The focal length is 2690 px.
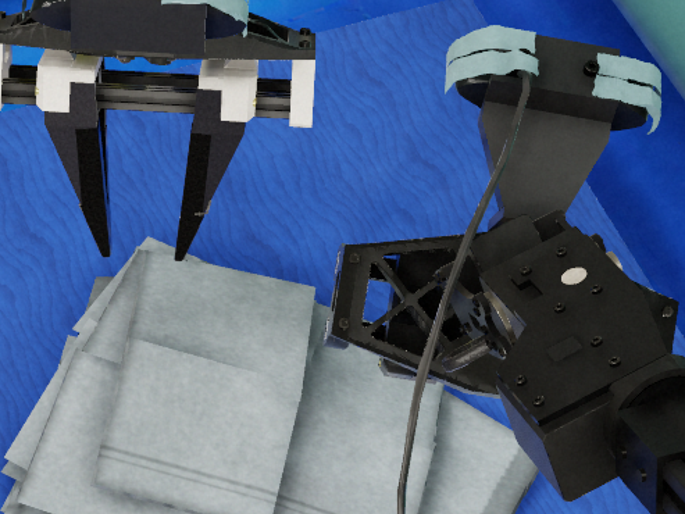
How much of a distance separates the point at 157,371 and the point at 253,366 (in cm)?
4.8

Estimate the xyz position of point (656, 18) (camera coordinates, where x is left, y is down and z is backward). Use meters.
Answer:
(-0.176, -0.134, -1.506)

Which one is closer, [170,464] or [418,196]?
[170,464]

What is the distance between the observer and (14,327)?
4.405 ft

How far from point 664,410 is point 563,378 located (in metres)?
0.044

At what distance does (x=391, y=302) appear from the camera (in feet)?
3.910

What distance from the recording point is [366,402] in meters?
1.309

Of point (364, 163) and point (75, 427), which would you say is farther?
point (364, 163)

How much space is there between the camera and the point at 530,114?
1.149 meters

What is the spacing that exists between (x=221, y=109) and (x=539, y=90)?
0.152m

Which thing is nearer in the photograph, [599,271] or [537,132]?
[599,271]

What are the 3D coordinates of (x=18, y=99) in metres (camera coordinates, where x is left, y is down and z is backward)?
(0.146, -0.071, -1.210)

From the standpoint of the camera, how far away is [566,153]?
114.8cm

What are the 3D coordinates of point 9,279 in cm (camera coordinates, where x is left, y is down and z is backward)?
(16.8, 1.2, -136.0)

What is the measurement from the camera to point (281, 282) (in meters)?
1.322

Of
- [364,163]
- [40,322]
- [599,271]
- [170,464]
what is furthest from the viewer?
[364,163]

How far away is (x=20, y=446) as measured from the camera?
1.264m

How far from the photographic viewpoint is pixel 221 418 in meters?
1.259

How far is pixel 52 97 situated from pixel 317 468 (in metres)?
0.223

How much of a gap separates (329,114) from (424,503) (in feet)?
0.833

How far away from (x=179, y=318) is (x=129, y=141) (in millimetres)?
170

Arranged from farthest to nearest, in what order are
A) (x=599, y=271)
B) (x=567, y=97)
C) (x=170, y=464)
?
1. (x=170, y=464)
2. (x=567, y=97)
3. (x=599, y=271)

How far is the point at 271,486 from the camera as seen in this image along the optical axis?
4.126 ft
